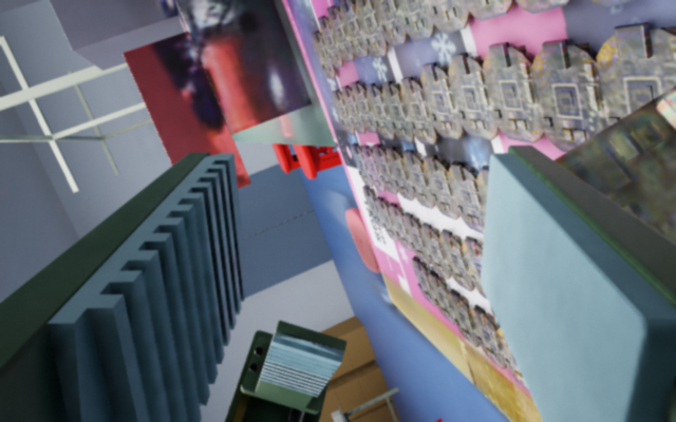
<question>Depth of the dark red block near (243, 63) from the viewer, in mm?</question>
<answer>997mm</answer>
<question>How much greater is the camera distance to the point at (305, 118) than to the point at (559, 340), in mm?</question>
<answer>1109mm</answer>
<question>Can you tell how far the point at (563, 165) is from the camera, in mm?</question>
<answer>119mm</answer>
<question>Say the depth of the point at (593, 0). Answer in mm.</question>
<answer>227mm</answer>
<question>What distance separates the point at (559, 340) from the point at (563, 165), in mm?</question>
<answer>76mm</answer>
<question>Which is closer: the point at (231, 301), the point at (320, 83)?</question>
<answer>the point at (231, 301)</answer>
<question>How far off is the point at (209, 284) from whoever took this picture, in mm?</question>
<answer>67mm</answer>
